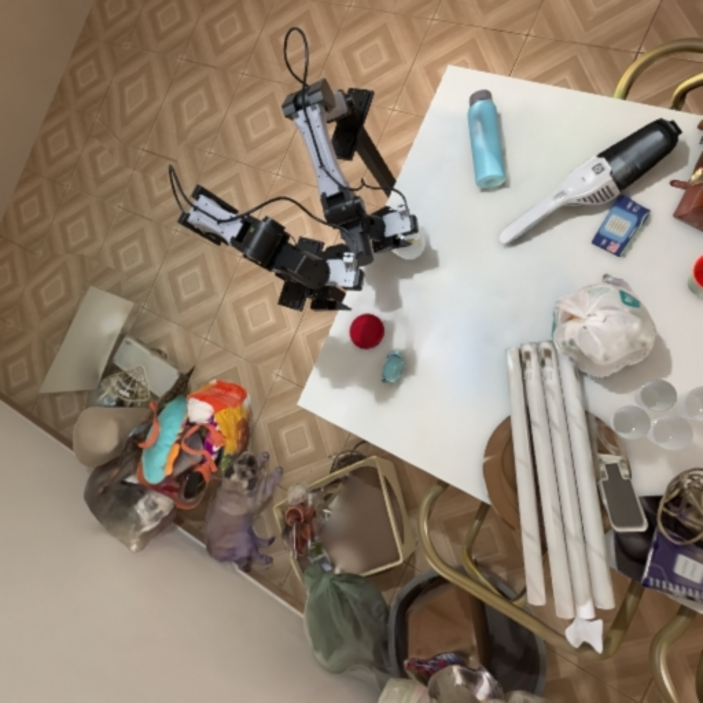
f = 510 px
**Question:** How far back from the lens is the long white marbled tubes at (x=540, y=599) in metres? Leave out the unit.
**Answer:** 1.09

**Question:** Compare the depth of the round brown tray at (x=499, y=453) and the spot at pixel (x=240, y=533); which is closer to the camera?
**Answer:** round brown tray at (x=499, y=453)

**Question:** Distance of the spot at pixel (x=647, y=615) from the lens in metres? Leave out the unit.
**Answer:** 1.70

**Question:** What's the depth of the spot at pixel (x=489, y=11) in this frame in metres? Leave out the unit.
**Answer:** 2.15

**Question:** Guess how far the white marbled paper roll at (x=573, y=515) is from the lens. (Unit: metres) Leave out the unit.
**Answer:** 1.09

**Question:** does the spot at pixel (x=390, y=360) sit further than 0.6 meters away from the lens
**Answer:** Yes.

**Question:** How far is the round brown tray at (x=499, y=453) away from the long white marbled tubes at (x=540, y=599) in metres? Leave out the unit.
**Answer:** 0.32

